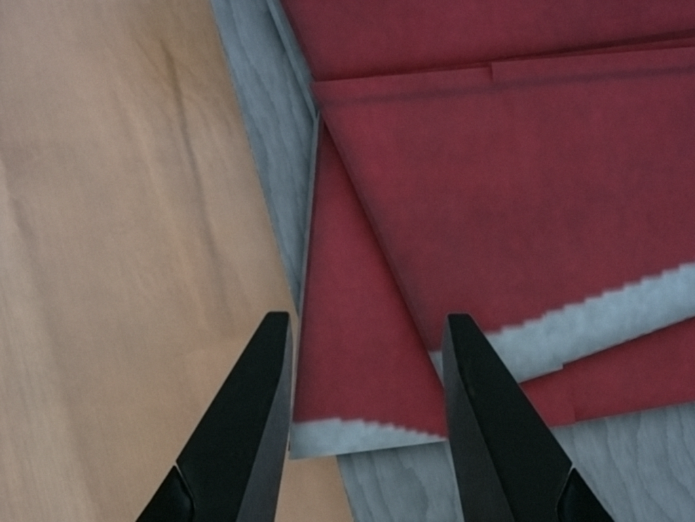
**Question:** Please report the distance between the lens and the spot at pixel (175,453).
(1) 37 cm
(2) 24 cm
**Answer:** (2)

**Question:** How far does the spot at pixel (341,202) lie from the point of view of this shot?
(1) 33 cm
(2) 7 cm
(3) 3 cm
(4) 15 cm
**Answer:** (4)

**Question:** Let me know the depth of the spot at pixel (686,97).
(1) 95 cm
(2) 52 cm
(3) 15 cm
(4) 28 cm
**Answer:** (3)

